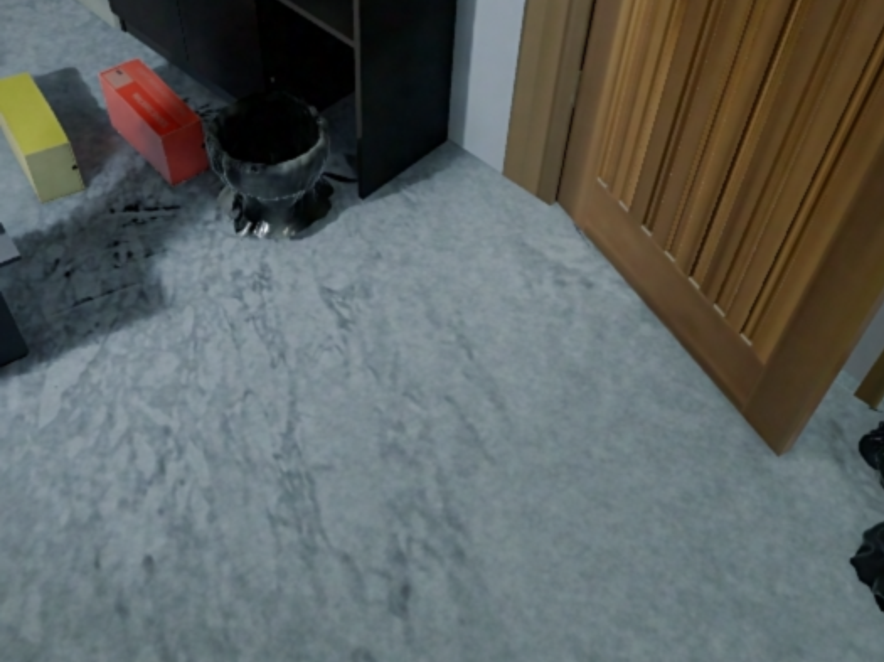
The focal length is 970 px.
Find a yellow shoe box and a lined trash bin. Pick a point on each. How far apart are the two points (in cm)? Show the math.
Yellow shoe box: pixel (39, 125), depth: about 227.9 cm
Lined trash bin: pixel (278, 172), depth: about 217.2 cm
Gap across the image: about 60.3 cm
Depth gap = 227.9 - 217.2 = 10.7 cm
Straight-line distance = sqrt(gap across the image^2 + depth gap^2) = sqrt(60.3^2 + 10.7^2) = 61.2 cm
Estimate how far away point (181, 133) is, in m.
2.336
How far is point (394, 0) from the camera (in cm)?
212.4
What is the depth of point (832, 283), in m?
1.780
